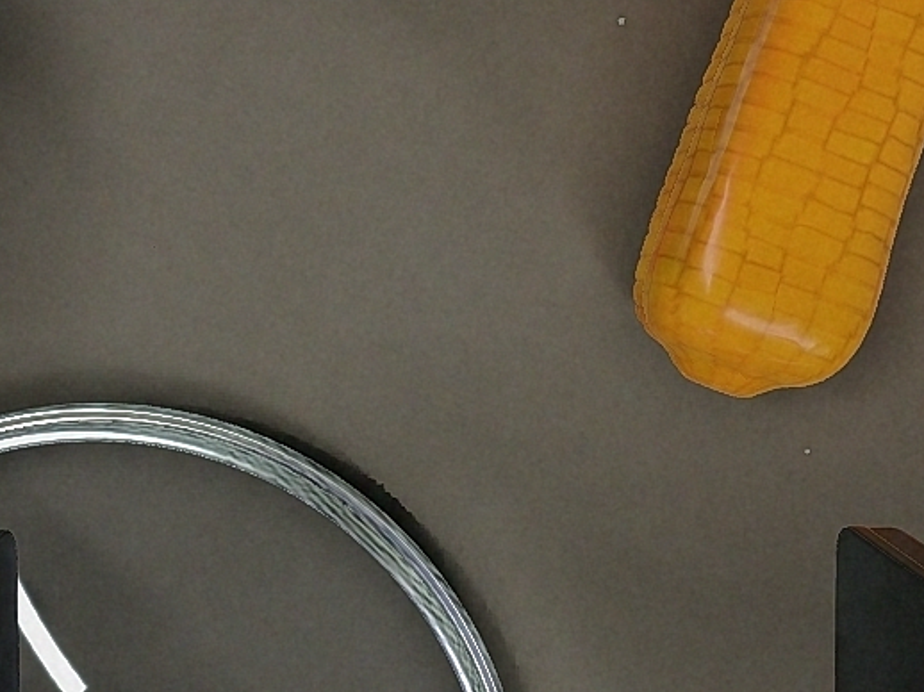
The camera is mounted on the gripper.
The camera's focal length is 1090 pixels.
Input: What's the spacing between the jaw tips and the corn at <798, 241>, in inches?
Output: Straight-line range from the fingertips to the corn at <798, 241>: 3.9 inches.
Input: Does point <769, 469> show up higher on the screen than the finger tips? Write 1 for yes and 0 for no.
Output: 1.
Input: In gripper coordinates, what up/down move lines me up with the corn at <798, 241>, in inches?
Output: The gripper's vertical error to the corn at <798, 241>, expressed in its own frame, is 1.4 inches up.
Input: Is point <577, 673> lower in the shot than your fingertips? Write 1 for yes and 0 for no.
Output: 1.
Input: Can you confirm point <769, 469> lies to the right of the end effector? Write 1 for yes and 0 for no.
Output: 1
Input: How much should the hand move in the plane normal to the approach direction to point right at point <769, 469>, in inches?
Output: Aligning the claw with point <769, 469> in the tool frame takes 2.9 inches right and 0.5 inches down.
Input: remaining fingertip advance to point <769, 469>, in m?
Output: Measured along the approach axis, the fingertips are short of point <769, 469> by 0.101 meters.
